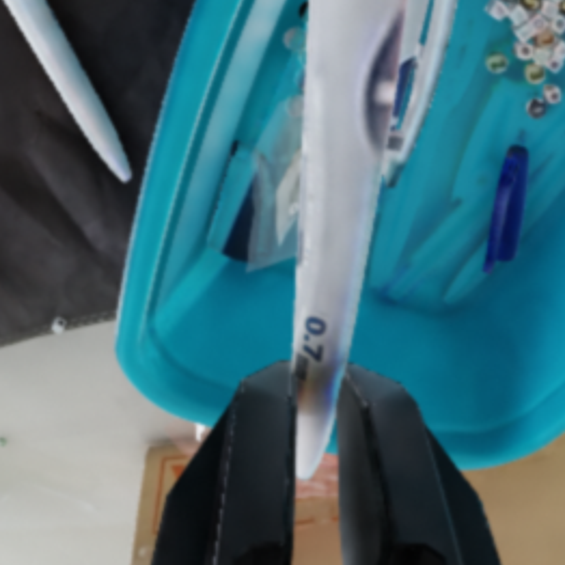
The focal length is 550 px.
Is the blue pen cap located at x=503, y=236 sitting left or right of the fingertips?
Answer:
For the blue pen cap located at x=503, y=236, it's right.
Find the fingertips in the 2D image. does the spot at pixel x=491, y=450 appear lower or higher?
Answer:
The spot at pixel x=491, y=450 is lower in the 2D image.
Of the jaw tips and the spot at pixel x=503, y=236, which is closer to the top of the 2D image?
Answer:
The spot at pixel x=503, y=236 is nearer the top of the 2D image than the jaw tips.
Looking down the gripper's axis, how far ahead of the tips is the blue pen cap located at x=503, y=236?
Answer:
0.084 metres more.
